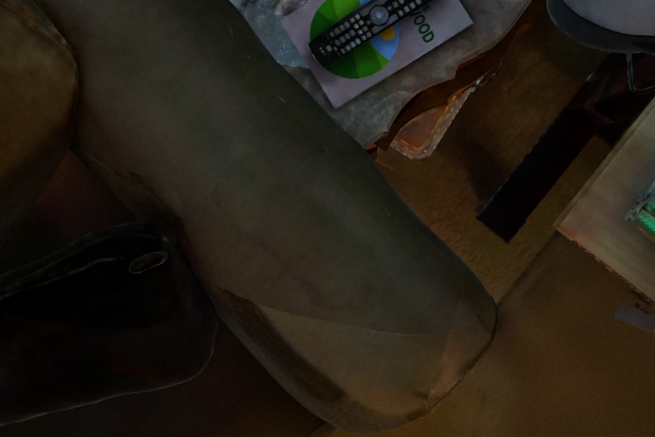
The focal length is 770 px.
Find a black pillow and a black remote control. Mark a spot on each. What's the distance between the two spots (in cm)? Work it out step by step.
Black pillow: at (15, 350), depth ≈ 96.9 cm
Black remote control: at (341, 34), depth ≈ 109.4 cm
Gap across the image ≈ 59.1 cm
Depth gap = 109.4 - 96.9 = 12.5 cm
Distance = sqrt(gap across the image^2 + depth gap^2) = sqrt(59.1^2 + 12.5^2) = 60.4 cm
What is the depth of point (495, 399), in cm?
157.8
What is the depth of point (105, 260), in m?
0.96
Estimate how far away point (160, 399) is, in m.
1.24
